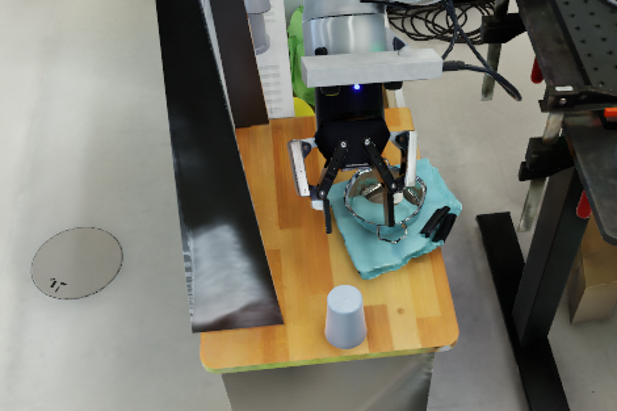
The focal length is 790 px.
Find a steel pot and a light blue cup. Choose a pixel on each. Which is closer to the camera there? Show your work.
Steel pot: at (416, 193), depth ≈ 100.5 cm
Light blue cup: at (352, 330), depth ≈ 87.6 cm
Compare the depths: 87.6 < 100.5
Closer to the camera: light blue cup
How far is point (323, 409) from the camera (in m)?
1.105
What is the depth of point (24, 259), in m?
1.708
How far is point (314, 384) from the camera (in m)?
1.043
